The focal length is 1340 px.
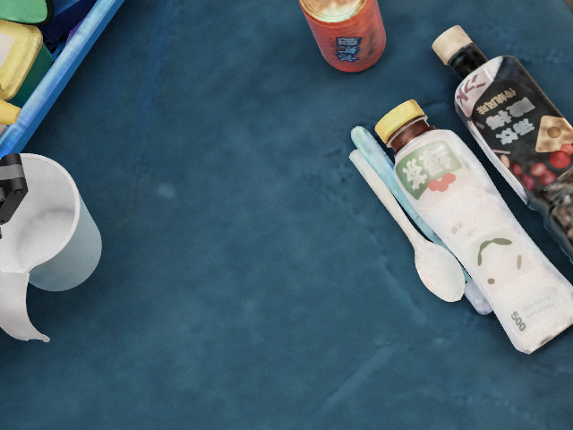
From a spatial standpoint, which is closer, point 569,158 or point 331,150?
point 569,158

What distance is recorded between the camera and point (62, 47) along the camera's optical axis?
3.743ft

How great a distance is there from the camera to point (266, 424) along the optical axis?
1.070 m

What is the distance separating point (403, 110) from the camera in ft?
3.457

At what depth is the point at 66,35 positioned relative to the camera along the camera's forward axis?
1143mm

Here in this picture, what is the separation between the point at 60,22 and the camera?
1.095 meters

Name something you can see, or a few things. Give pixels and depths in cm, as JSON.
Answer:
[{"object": "dark drink bottle", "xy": [482, 97], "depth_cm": 104.1}, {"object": "white spoon", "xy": [443, 272], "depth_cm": 107.6}, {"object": "white bottle", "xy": [439, 159], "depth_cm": 103.2}]

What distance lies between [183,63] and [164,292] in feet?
0.641

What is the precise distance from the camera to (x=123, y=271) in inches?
43.47

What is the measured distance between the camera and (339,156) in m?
1.105

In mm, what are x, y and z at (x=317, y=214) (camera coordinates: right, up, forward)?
(25, 0, 1098)

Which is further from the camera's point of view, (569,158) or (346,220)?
(346,220)

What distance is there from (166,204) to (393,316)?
21.0cm

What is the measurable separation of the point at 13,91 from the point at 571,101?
1.483ft

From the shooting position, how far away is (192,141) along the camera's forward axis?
111.9 cm

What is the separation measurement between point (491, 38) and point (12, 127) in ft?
1.302

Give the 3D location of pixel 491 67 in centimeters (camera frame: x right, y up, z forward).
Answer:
(16.0, 11.5, 104.5)
